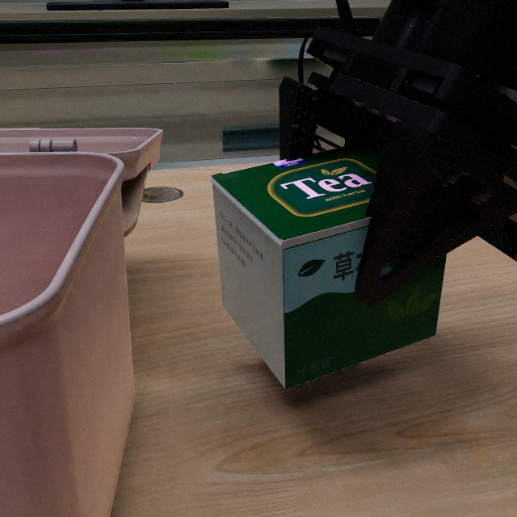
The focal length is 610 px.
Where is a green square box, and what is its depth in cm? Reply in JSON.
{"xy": [297, 301], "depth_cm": 24.7}
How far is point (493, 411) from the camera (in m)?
0.302
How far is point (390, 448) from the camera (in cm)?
27.8
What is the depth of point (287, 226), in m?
0.240
